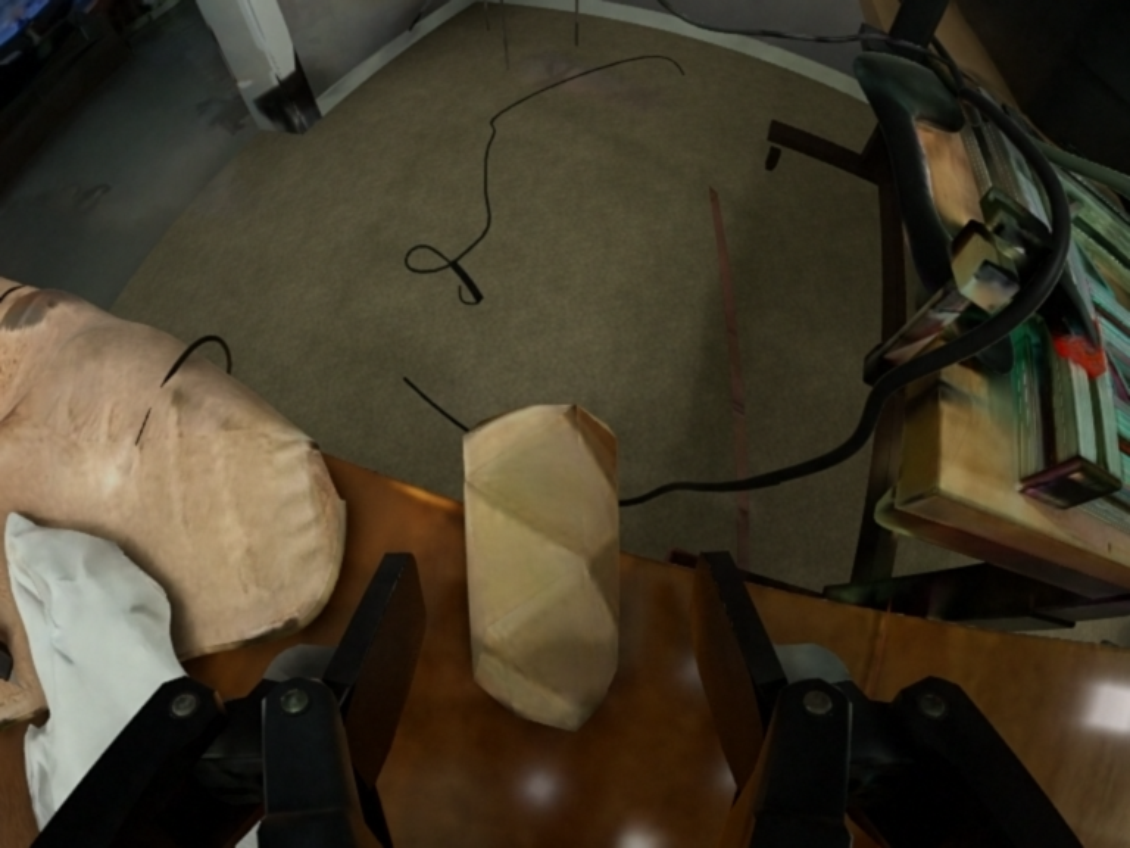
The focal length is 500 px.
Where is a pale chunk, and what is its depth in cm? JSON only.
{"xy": [512, 541], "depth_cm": 10.3}
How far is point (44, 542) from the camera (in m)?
0.098
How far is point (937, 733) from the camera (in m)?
0.047
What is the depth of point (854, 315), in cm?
106.6
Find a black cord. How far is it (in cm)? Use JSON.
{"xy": [1002, 119], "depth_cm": 12.7}
